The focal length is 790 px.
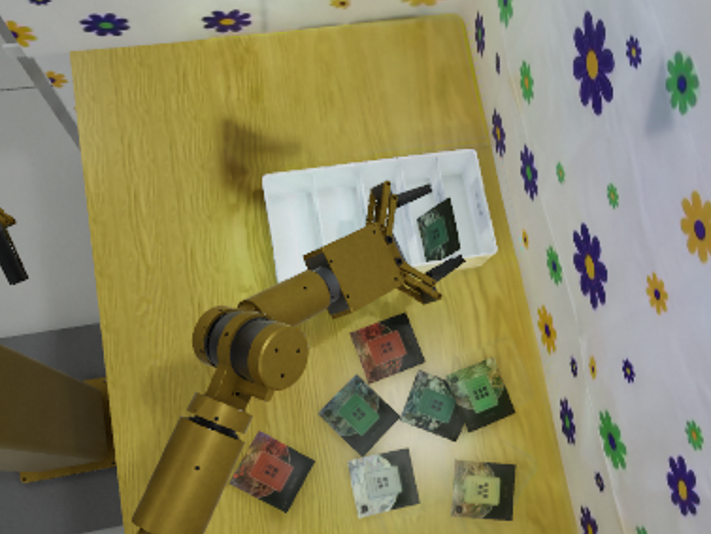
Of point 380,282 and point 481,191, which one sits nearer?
point 380,282

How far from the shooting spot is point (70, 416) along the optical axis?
59.54 inches

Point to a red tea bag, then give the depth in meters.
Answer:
[283,470], 1.078 meters

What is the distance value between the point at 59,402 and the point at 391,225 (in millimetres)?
799

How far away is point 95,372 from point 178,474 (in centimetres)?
114.6

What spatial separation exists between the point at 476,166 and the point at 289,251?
297mm

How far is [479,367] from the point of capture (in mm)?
1129

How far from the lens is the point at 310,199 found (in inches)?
46.73

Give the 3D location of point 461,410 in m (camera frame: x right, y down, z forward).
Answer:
(0.150, 0.203, 1.108)

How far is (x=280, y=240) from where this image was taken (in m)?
1.167

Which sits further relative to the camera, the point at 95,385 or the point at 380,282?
the point at 95,385

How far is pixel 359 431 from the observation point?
109.8 cm

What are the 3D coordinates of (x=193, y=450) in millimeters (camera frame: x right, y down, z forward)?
(-147, 167, 734)

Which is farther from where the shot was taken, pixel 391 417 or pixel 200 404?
pixel 391 417

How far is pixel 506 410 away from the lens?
1.118 meters

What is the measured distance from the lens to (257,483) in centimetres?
107.2

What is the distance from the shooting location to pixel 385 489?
107.9 centimetres

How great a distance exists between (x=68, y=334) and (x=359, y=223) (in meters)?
0.925

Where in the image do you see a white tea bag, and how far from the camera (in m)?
(398, 487), 1.082 m

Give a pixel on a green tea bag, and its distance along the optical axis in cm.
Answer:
(468,385), 111.8 cm
